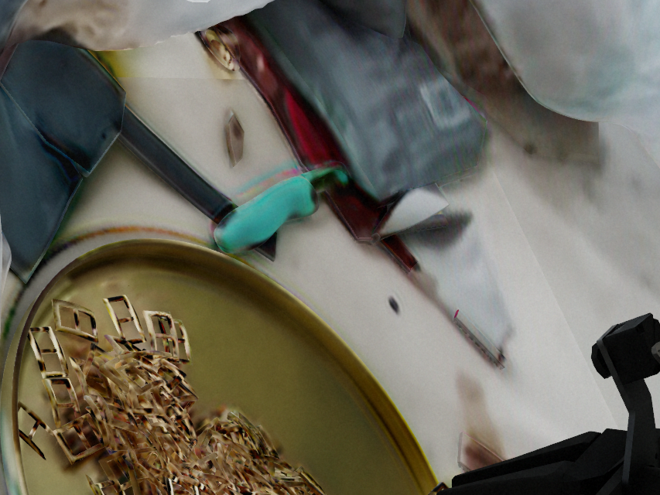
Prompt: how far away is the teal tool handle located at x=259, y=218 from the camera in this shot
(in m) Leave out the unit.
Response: 1.45

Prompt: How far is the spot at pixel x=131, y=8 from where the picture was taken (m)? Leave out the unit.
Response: 1.39

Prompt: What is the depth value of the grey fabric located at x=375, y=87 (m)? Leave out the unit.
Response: 1.61

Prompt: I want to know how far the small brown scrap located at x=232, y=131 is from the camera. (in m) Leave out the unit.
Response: 1.48

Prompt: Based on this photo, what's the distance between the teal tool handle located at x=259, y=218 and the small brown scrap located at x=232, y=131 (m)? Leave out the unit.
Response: 0.07

